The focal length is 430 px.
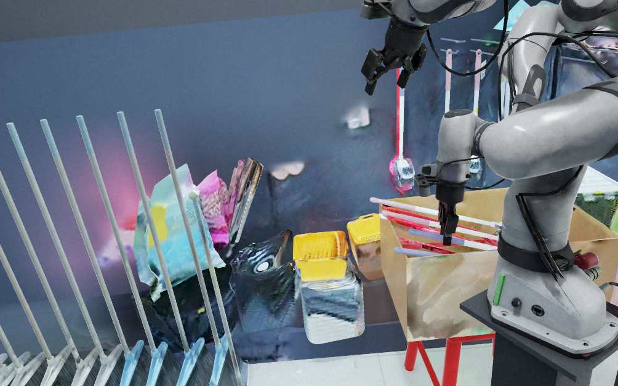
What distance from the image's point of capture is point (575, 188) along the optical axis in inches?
28.71

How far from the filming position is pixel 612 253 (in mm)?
1130

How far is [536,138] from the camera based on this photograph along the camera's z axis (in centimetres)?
63.6

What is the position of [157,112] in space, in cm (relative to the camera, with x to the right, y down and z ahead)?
(-40.9, -21.8, 117.0)

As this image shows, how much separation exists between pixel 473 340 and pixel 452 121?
635mm

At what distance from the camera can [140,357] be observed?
1.654 metres

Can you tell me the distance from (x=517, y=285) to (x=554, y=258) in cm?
8.0

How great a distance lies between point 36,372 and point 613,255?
196.9cm

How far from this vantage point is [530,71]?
1.061 metres

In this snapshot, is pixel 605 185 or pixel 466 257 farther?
pixel 605 185

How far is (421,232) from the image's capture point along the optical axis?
3.960 feet

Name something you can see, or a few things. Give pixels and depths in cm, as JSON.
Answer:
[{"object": "blue-grey handled brush", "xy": [472, 244], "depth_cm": 119.9}, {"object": "yellow basket", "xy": [328, 259], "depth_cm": 162.3}, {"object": "grey headed broom", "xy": [83, 381], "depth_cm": 154.7}, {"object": "blue headed broom", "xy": [192, 372], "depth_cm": 157.1}]

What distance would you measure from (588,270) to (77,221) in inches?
52.61

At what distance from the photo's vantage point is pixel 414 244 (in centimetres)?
117.7

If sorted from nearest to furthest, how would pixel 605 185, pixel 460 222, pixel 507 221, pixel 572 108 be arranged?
pixel 572 108
pixel 507 221
pixel 460 222
pixel 605 185

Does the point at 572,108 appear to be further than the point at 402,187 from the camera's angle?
No

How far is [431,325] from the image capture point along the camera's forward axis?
1199 millimetres

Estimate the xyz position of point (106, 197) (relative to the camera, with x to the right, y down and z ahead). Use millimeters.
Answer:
(-606, 15, 1296)
